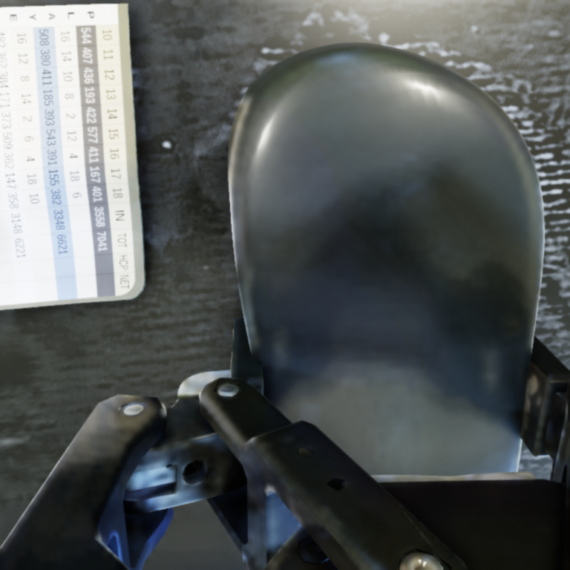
<question>Which is the closer of the two, the spot at pixel 409,401 or the spot at pixel 103,195?</question>
<answer>spot at pixel 409,401</answer>
<question>depth from camera for the spot at pixel 214,258
Measure in centimetres. A rough figure will do. Just the number.</question>
<answer>21</answer>
<question>Find the distance between the spot at pixel 528,95 and the camera. Measure in centimetres. A rough figure will do. Just the number.</question>
<answer>20</answer>
<question>In this picture, how far from the camera is the spot at pixel 61,427? Measure in centimetres. A rough figure will do. Just the number.</question>
<answer>22</answer>
